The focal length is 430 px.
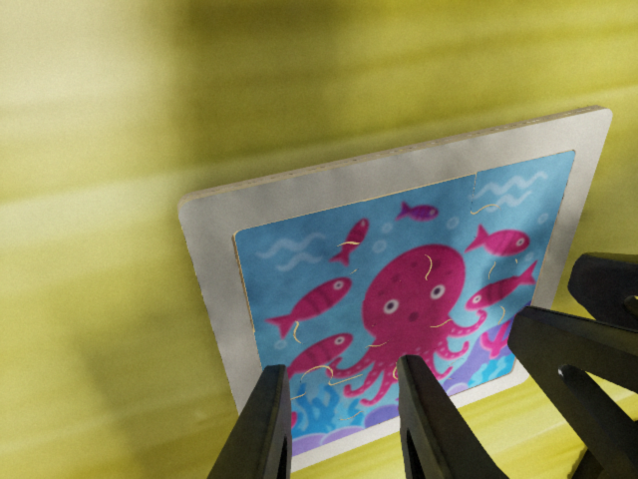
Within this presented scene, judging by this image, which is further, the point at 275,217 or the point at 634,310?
the point at 634,310

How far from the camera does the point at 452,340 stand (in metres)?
0.139

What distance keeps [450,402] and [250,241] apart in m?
0.052

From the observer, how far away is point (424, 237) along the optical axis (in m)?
0.110

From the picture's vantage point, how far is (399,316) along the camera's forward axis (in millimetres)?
124

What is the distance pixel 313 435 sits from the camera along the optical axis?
14.1 centimetres

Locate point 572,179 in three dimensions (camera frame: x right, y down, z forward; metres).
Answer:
(0.070, -0.017, 0.118)

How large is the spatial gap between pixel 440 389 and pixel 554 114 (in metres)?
0.075

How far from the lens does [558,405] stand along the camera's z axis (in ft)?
0.352

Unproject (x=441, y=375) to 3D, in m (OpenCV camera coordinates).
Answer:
(0.042, 0.047, 0.148)

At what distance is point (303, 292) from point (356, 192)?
2.9 cm

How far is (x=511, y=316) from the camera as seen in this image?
14.4 cm

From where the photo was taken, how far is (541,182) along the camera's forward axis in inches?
4.50

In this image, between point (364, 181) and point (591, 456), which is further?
point (591, 456)

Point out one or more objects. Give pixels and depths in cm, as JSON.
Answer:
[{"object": "puzzle tray", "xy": [219, 254], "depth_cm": 9.3}]

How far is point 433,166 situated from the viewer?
10.0 cm

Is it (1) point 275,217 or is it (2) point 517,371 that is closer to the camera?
(1) point 275,217

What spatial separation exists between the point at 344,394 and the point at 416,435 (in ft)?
0.185
